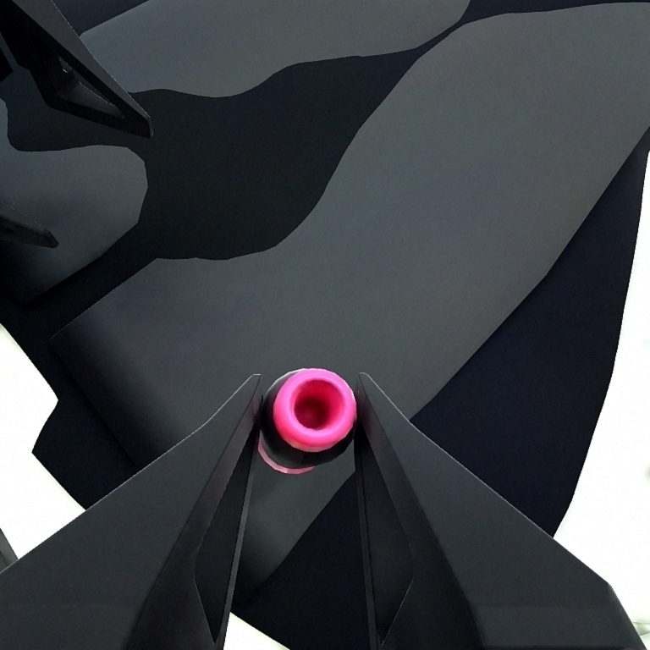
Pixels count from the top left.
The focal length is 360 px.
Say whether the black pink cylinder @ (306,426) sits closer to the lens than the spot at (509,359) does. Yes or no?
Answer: Yes.
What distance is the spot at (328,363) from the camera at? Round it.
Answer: Roughly 11 in.
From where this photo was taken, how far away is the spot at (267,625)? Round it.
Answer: Roughly 9 in.
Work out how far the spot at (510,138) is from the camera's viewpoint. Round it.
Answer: Roughly 14 in.
